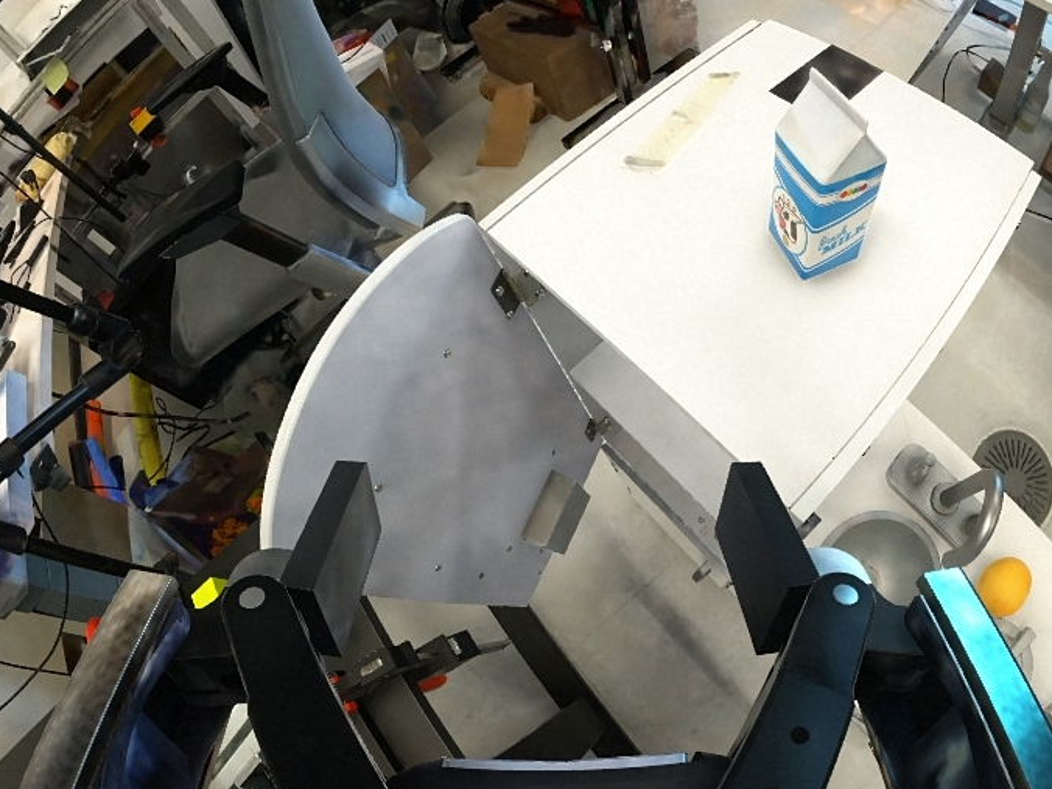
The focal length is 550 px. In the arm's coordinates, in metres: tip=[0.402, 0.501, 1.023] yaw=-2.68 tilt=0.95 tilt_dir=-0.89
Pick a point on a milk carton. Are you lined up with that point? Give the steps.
Milk carton: at (845, 187)
Going straight down, the gripper lands at: (682, 588)
Offset right in the image: about 0.117 m
Offset up in the image: about 0.123 m
Image right, in the arm's axes = (cos(yaw), sin(yaw)) = (cos(-2.68), sin(-2.68)) = (-0.895, -0.445)
Image up, in the arm's axes = (-sin(yaw), cos(yaw)) = (0.445, -0.895)
Move = offset right * image right + offset up * image up = 0.117 * (-0.895, -0.445) + 0.123 * (0.445, -0.895) = (-0.050, -0.162) m
New position = tip + move = (0.402, 0.501) + (-0.050, -0.162) = (0.352, 0.339) m
Length of the move = sqrt((-0.050)^2 + (-0.162)^2) = 0.170 m
Lined up (within 0.02 m)? 0.170 >= 0.02, so no
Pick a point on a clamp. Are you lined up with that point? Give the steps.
Clamp: at (438, 655)
Going straight down, the gripper lands at: (682, 588)
Offset right in the image: about -0.158 m
Offset up in the image: about -0.071 m
Image right, in the arm's axes = (cos(yaw), sin(yaw)) = (cos(-2.68), sin(-2.68)) = (-0.895, -0.445)
Image up, in the arm's axes = (-sin(yaw), cos(yaw)) = (0.445, -0.895)
Move = offset right * image right + offset up * image up = -0.158 * (-0.895, -0.445) + (-0.071) * (0.445, -0.895) = (0.110, 0.134) m
New position = tip + move = (0.402, 0.501) + (0.110, 0.134) = (0.512, 0.635) m
Length of the move = sqrt(0.110^2 + 0.134^2) = 0.173 m
Lined up (within 0.02 m)? 0.173 >= 0.02, so no
